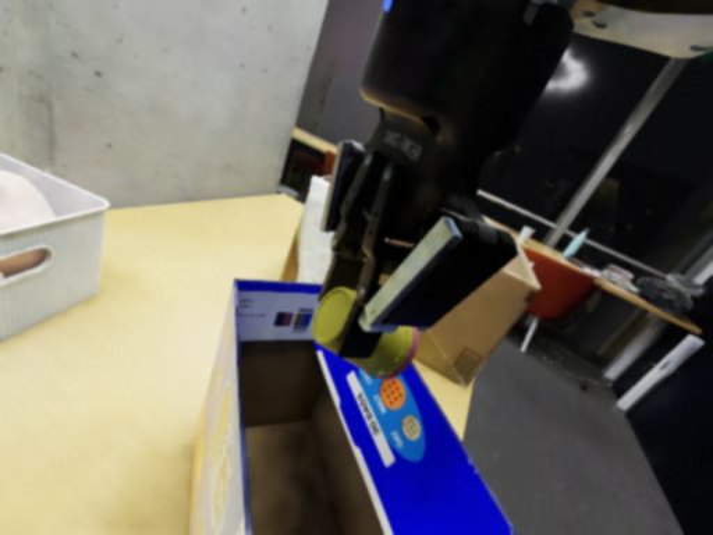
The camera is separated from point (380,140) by seventeen centimetres.
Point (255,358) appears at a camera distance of thirty-seven centimetres.
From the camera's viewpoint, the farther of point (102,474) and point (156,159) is point (156,159).
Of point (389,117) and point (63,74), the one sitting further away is point (63,74).
